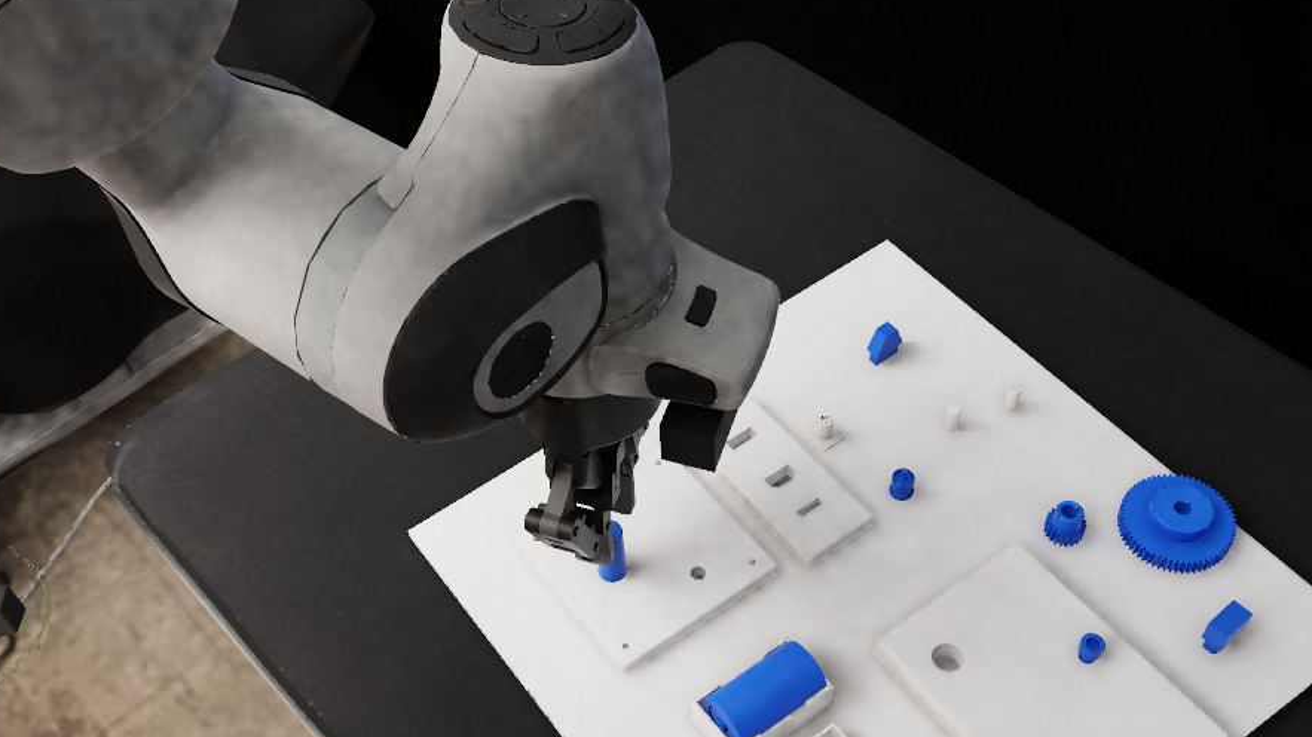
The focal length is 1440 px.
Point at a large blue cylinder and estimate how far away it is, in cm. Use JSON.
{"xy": [785, 679], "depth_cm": 76.1}
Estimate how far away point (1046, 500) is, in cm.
84.8
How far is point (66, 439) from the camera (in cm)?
200.3
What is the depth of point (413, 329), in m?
0.498
